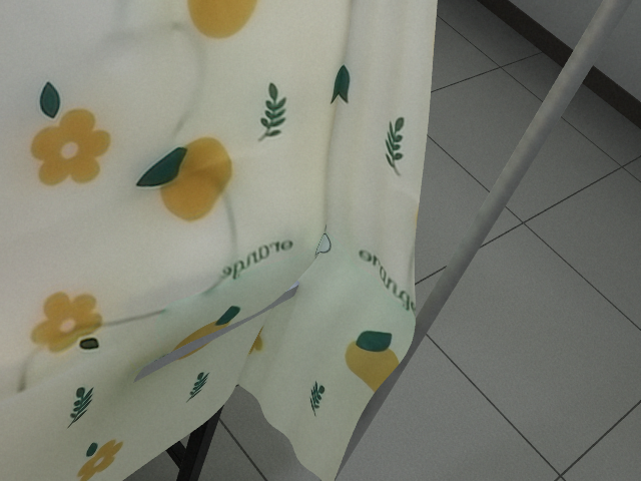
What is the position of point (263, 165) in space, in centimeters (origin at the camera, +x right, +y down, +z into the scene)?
(-6.1, -8.0, 85.2)

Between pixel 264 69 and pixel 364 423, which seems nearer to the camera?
pixel 264 69

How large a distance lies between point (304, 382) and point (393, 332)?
229 mm

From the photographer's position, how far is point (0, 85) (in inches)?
23.53

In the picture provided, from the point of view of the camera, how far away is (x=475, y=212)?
7.989ft

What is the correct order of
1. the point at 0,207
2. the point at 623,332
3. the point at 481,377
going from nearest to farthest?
the point at 0,207 < the point at 481,377 < the point at 623,332

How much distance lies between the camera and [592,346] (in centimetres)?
218.9

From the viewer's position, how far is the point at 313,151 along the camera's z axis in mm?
892

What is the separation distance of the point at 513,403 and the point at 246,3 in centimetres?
150.4

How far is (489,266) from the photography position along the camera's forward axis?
7.525 feet

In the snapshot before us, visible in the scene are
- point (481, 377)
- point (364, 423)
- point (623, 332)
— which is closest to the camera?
point (364, 423)

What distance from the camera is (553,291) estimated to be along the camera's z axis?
2295mm

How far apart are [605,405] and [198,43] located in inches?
67.25

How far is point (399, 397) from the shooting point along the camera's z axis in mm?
1904

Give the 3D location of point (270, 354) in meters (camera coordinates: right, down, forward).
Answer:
(-0.074, 0.170, 1.194)

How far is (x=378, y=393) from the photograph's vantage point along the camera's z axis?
3.734 feet

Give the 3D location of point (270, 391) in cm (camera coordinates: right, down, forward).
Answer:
(-7.6, 23.1, 122.1)

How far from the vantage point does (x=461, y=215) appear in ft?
7.90

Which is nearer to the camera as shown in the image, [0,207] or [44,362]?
[0,207]

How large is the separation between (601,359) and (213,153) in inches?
65.78

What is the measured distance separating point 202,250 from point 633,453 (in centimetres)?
153.6

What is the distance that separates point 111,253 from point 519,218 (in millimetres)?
1884

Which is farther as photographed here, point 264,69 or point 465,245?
point 465,245
